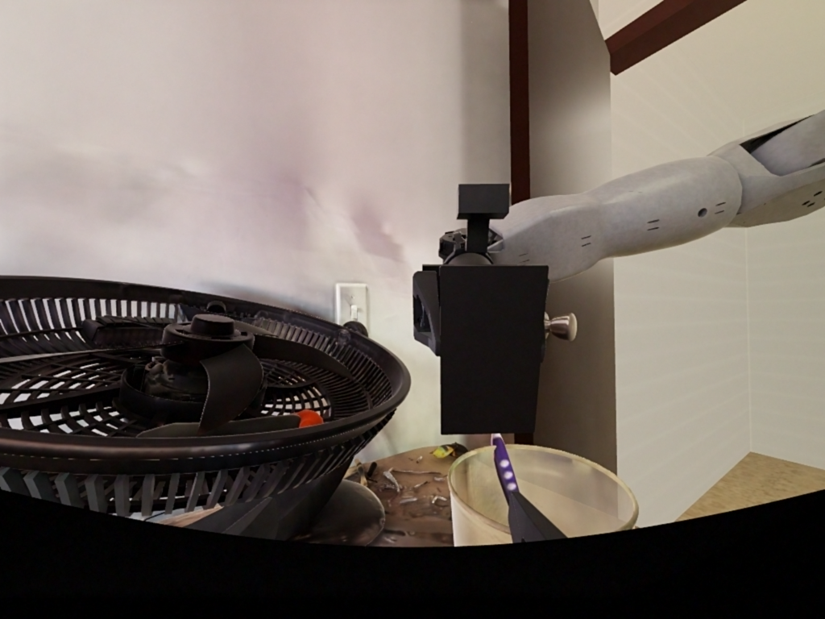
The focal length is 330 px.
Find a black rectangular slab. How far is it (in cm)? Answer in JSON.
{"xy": [499, 375], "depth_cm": 23.1}
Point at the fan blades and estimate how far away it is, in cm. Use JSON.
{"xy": [221, 382], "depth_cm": 28.5}
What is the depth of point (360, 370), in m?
0.503
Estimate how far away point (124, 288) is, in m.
0.465
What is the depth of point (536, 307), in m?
0.221
